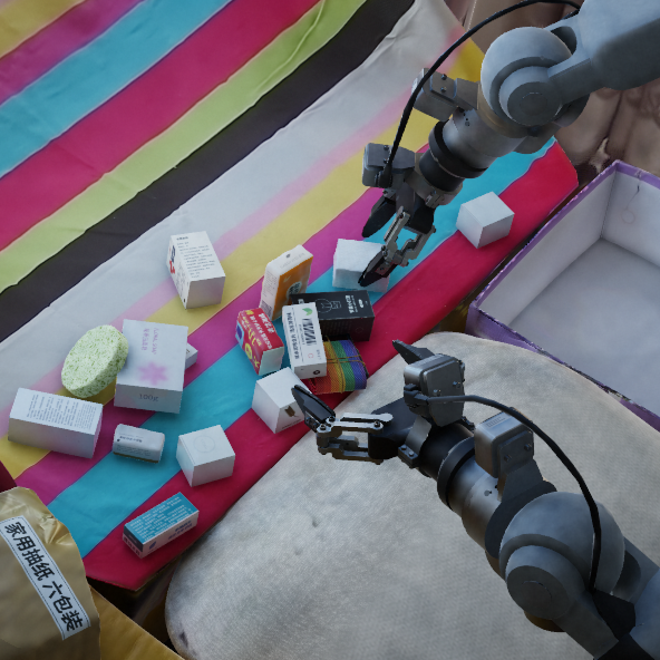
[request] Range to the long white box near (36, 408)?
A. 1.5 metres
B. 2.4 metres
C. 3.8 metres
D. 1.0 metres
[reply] B.
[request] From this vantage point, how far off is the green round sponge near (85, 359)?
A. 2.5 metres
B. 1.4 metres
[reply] A.
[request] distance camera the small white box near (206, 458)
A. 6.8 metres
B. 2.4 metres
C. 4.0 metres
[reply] B.
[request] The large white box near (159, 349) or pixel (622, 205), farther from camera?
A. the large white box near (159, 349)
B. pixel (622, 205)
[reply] B.
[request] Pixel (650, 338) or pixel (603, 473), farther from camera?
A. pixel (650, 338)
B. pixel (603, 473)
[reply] A.
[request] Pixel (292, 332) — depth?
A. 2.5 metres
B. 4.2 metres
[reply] A.
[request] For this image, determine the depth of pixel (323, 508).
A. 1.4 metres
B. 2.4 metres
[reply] B.
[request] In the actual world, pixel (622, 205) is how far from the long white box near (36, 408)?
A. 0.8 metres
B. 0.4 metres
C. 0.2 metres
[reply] A.
